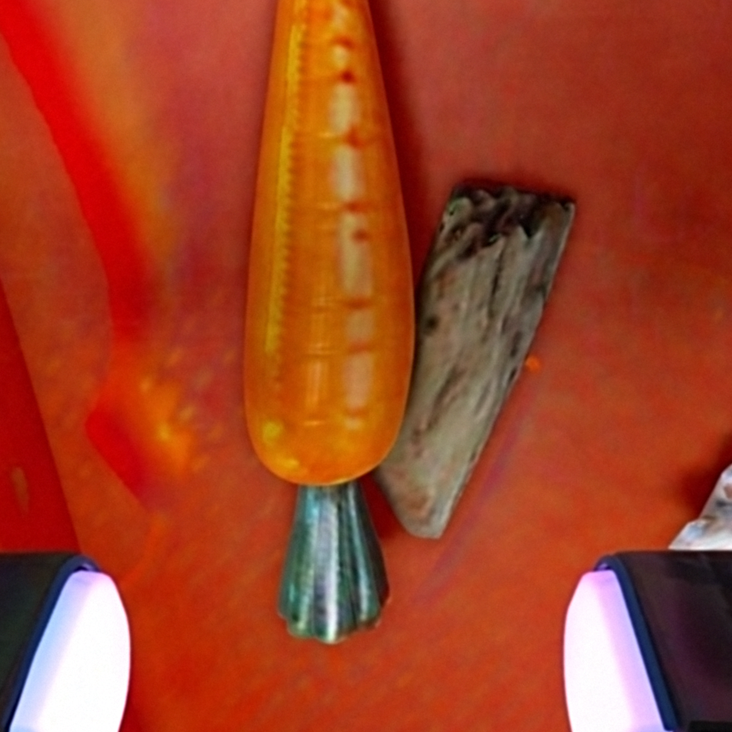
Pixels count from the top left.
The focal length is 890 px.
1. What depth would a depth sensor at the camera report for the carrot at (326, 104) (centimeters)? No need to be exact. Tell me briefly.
About 13 cm from the camera.
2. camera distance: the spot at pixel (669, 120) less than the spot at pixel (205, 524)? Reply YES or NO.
YES
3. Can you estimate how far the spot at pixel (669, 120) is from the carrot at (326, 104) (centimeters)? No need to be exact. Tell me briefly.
Looks like 6 cm.
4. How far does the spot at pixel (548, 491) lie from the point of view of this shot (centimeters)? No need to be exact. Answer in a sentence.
The camera is 18 cm from the spot at pixel (548, 491).
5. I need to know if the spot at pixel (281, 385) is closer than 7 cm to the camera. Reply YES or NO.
NO
